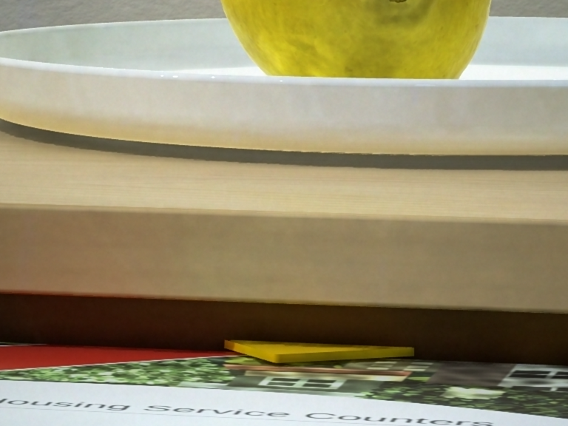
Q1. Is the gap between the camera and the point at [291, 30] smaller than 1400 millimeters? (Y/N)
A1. Y

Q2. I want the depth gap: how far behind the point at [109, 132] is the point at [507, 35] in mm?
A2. 213 millimeters

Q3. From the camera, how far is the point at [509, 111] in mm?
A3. 670 millimeters

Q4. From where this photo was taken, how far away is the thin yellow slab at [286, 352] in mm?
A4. 591 millimeters

